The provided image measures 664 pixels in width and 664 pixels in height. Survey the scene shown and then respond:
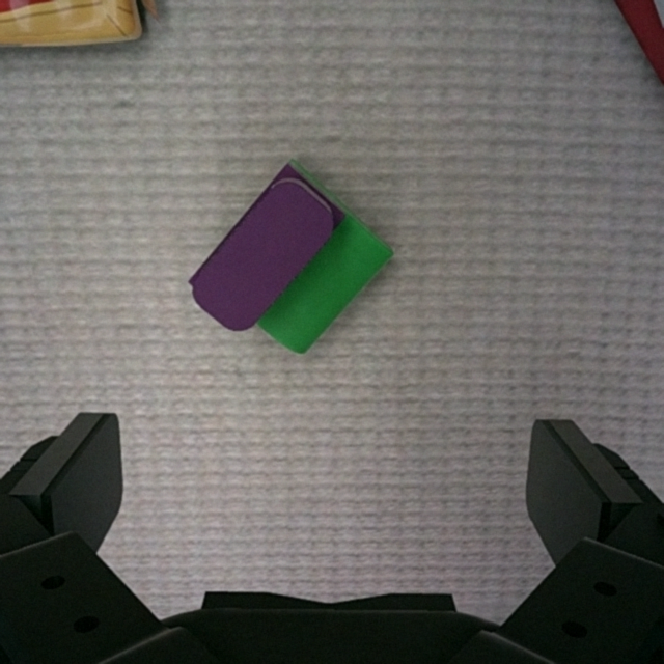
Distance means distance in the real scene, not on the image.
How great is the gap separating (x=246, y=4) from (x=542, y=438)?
25.2cm

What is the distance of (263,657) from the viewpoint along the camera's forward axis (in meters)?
0.077

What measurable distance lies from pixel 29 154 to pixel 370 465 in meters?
0.226

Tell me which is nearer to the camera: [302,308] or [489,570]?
[302,308]

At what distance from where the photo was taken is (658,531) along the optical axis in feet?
0.332

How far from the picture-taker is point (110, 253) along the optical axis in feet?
1.126

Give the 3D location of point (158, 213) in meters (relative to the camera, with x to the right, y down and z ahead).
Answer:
(-0.083, -0.057, 0.338)

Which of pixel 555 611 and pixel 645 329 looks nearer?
pixel 555 611

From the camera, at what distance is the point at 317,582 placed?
390 mm

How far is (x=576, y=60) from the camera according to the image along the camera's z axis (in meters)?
0.323

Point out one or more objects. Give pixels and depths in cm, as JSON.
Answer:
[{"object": "purple block", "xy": [289, 214], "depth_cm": 26.2}]

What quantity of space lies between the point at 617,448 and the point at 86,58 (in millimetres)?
324

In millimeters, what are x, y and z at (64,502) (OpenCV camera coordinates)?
(-43, 28, 116)

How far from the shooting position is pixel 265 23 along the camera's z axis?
0.316 metres

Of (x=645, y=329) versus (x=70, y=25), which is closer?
(x=70, y=25)

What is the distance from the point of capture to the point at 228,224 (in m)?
0.340

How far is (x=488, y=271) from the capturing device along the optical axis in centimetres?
34.9

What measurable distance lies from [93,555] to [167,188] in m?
0.273
